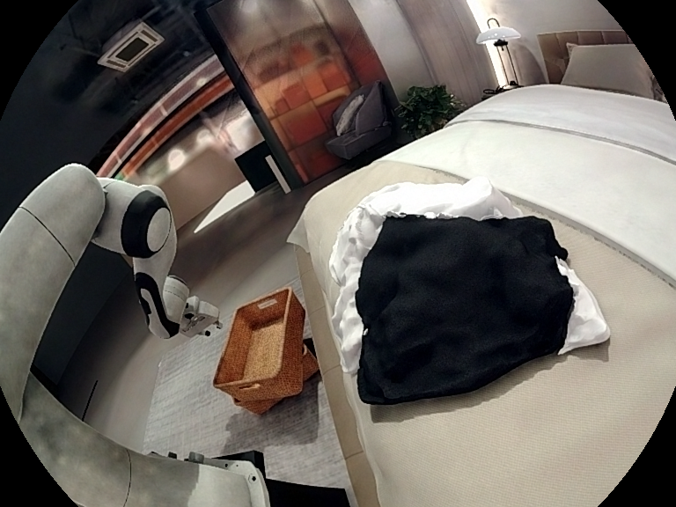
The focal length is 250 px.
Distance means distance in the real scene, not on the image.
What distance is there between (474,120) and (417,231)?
89.0 cm

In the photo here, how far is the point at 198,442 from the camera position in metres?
0.760

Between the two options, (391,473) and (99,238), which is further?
(99,238)

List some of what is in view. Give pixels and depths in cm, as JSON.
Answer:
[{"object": "black clothes", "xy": [505, 290], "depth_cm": 21.9}, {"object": "brown woven box", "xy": [277, 328], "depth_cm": 97.1}]

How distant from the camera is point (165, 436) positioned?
32.51 inches

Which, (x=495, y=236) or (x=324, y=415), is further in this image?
(x=324, y=415)

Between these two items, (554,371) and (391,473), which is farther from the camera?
(391,473)

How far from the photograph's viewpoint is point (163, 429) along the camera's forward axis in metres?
0.869

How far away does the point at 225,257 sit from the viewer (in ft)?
7.767

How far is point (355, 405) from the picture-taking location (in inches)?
16.55

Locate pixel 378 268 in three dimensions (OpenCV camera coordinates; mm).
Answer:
(57, 20, 347)

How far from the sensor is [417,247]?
313 mm

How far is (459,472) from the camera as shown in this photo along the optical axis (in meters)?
0.158

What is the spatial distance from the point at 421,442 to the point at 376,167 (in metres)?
0.825

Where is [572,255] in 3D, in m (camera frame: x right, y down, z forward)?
(0.343, 0.003, 0.252)

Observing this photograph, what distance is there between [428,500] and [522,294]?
0.239 metres

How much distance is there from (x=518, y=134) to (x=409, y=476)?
87.4 centimetres

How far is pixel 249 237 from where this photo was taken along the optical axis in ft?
8.187
